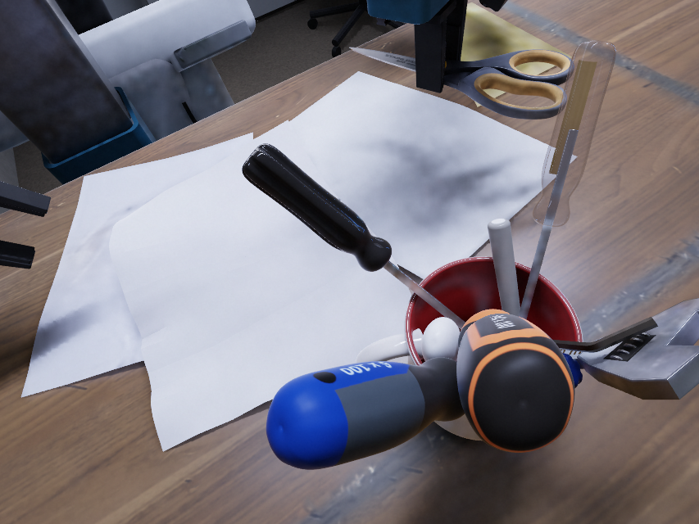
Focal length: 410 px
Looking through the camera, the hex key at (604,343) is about 18.0 centimeters away.
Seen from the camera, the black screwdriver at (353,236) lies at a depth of 21.2 centimeters.
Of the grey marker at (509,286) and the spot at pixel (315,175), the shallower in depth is the grey marker at (509,286).
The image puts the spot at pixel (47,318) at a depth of 37.9 centimeters.
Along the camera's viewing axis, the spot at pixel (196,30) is 72.1 centimeters out.
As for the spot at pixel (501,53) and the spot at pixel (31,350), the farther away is the spot at pixel (501,53).
